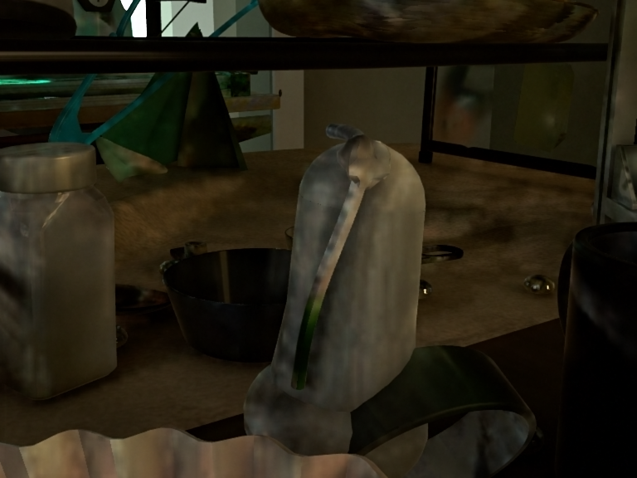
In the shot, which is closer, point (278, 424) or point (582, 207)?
point (278, 424)

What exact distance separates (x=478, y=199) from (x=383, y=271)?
52.9 centimetres

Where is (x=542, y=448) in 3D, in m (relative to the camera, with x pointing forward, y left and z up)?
(0.286, -0.085, -0.080)

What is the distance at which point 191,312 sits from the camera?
34.3 cm

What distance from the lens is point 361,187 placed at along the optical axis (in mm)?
185

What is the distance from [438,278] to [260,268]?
126 millimetres

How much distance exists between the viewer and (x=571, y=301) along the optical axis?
243 millimetres

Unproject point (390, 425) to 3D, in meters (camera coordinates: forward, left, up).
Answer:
(0.206, -0.020, -0.051)

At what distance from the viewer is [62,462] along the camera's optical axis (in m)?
0.16

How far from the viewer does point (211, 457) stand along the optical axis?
0.512 ft

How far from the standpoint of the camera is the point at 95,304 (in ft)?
1.04

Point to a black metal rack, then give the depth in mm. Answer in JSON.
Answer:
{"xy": [163, 54], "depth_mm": 335}

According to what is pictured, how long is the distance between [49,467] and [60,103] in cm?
104.3

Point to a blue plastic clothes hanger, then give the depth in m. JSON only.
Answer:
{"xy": [60, 130], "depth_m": 0.603}

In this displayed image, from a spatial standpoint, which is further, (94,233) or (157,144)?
(157,144)

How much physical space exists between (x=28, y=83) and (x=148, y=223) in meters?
0.63

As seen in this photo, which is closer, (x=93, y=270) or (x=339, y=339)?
(x=339, y=339)

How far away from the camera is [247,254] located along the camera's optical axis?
0.42 m

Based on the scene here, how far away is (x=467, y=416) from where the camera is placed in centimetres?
26.8

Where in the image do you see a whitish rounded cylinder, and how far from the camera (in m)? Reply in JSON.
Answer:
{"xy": [350, 349], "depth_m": 0.207}
